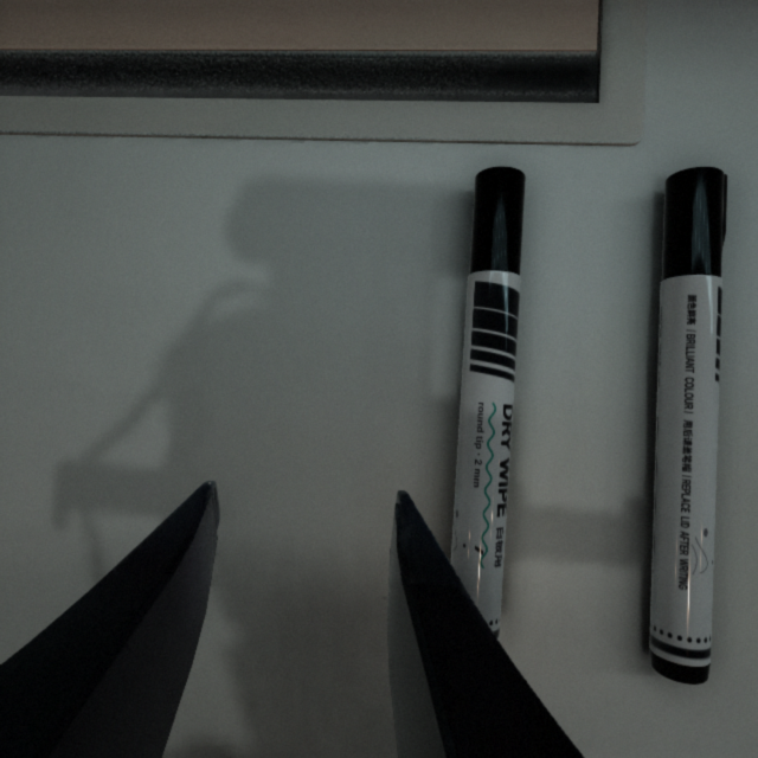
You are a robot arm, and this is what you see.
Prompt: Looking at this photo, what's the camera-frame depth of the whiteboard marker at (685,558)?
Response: I'd say 5.7 in.

